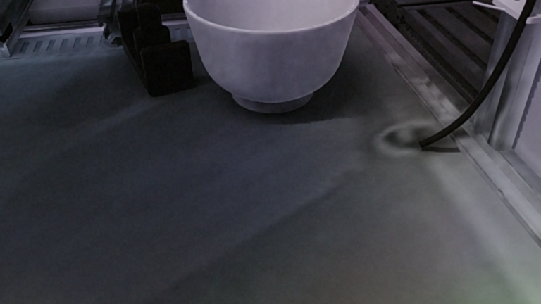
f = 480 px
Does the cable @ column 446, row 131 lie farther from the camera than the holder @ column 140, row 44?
no
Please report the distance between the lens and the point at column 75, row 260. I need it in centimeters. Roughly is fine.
24 cm
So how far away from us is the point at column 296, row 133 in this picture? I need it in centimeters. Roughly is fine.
32 cm
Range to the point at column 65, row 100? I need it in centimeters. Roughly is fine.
35 cm
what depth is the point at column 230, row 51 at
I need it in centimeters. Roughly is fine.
29 cm
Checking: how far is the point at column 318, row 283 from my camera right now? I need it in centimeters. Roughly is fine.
22 cm
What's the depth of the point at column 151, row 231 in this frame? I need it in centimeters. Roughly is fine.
25 cm
